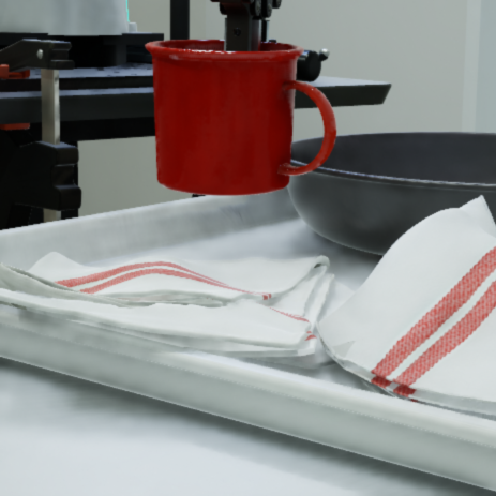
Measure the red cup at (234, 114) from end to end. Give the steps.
Real size ≈ 10.1 cm
Edges: (155, 122), (331, 106)
Apparent size = √((331 − 155)² + (122 − 106)²) = 177 px
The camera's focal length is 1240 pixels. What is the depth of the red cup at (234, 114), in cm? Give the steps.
Depth = focal length × real size / apparent size = 1240 × 10.1 / 177 = 70.8 cm
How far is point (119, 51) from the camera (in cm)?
114.0
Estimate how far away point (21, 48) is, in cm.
92.2
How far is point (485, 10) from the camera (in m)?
2.64
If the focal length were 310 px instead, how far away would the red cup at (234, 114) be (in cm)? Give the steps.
Depth = focal length × real size / apparent size = 310 × 10.1 / 177 = 17.7 cm
